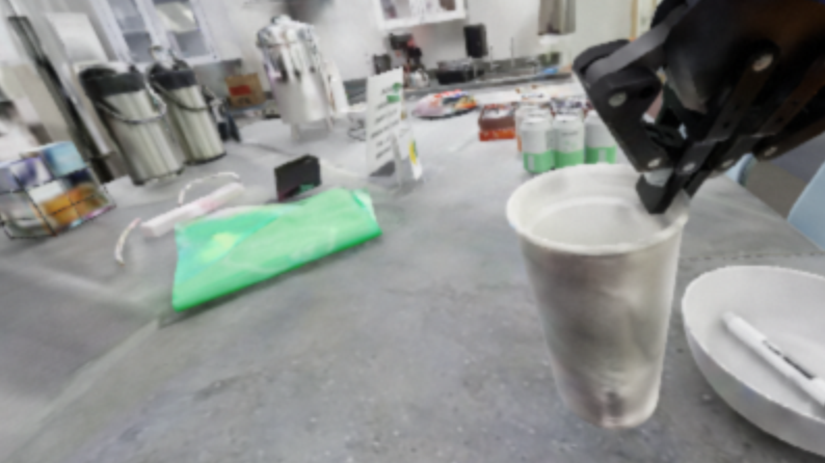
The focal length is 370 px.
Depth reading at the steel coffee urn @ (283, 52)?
Approximately 1343 mm.
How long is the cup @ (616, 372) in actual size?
Approximately 155 mm.
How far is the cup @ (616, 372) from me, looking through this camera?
Approximately 199 mm.
